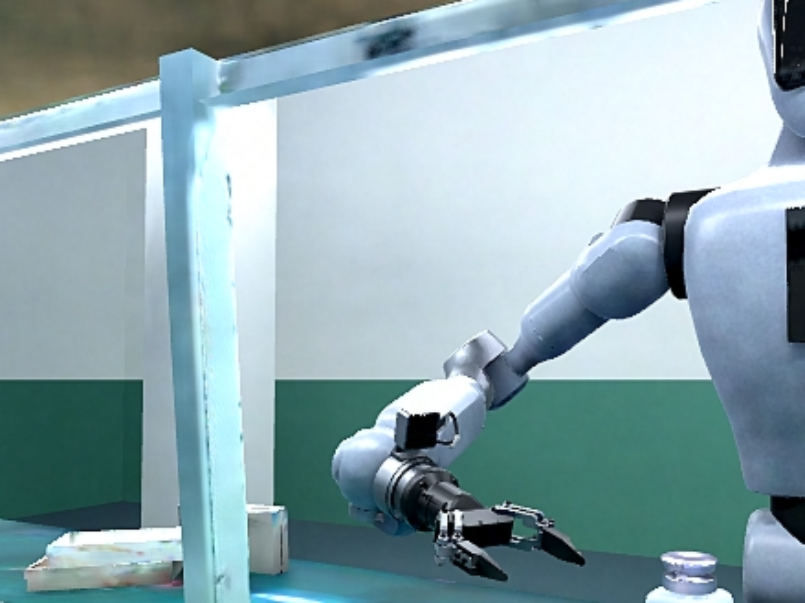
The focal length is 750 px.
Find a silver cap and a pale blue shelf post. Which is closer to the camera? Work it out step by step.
Silver cap: pixel (697, 572), depth ≈ 55.0 cm
Pale blue shelf post: pixel (206, 250), depth ≈ 62.0 cm
Compare the depths: 55.0 < 62.0
Answer: silver cap
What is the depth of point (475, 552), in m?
0.640
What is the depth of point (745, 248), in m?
0.792
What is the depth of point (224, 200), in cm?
63.8
